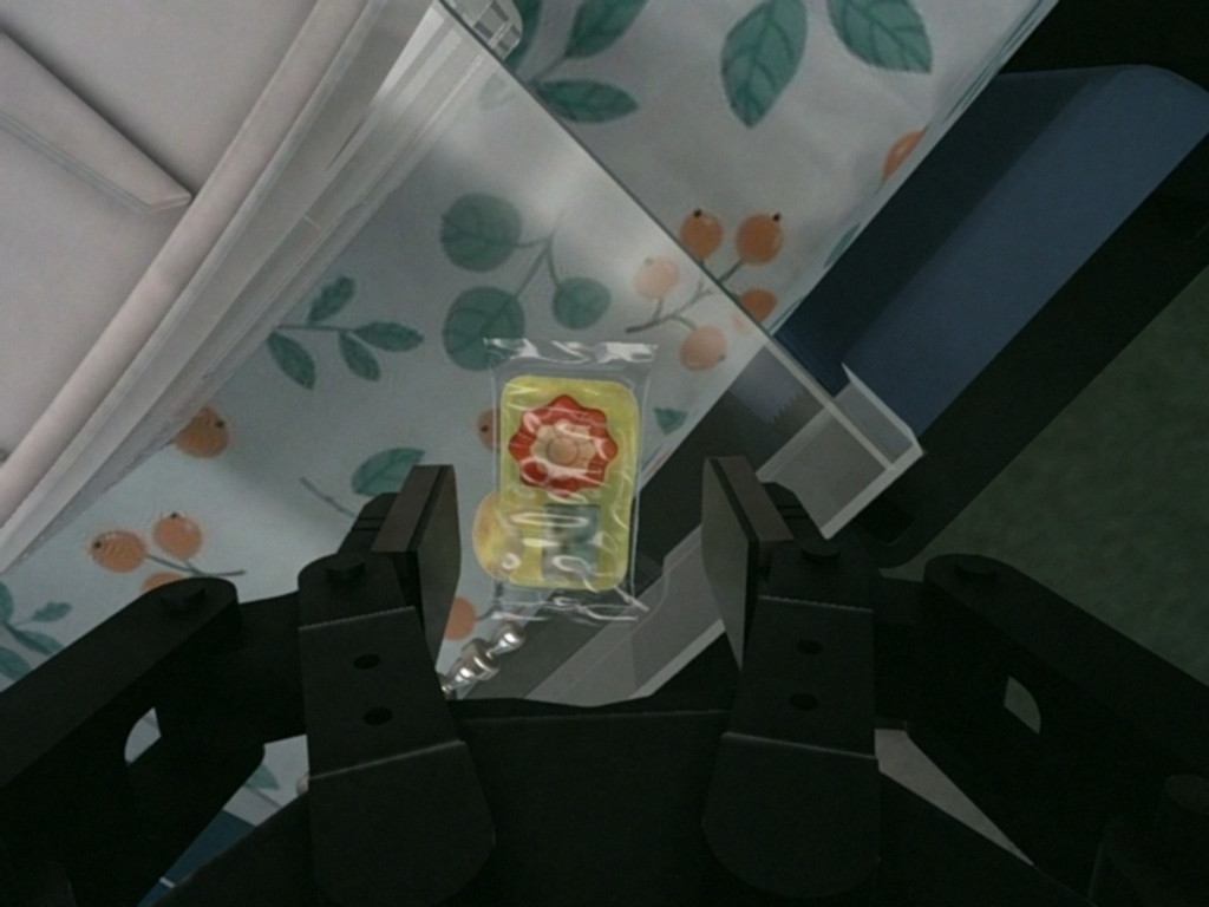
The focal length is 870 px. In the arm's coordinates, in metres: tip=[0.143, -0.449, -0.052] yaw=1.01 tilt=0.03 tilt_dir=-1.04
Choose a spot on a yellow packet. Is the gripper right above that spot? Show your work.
Yellow packet: pixel (562, 410)
Where the gripper would land: (580, 436)
Gap right in the picture ≈ -0.003 m
Gap up in the picture ≈ 0.007 m
Picture right, in the arm's axes = (cos(yaw), sin(yaw)) = (cos(1.01), sin(1.01)) = (0.532, 0.847)
Picture up, in the arm's axes = (-sin(yaw), cos(yaw)) = (-0.847, 0.532)
Move = gap right × picture right + gap up × picture up = -0.003 × (0.532, 0.847) + 0.007 × (-0.847, 0.532) = (-0.008, 0.001) m
Goal = tip + move = (0.143, -0.449) + (-0.008, 0.001) = (0.135, -0.448) m
Distance to move = √((-0.008)² + 0.001²) = 0.008 m
Lined up (within 0.02 m)? 0.008 < 0.02, so yes
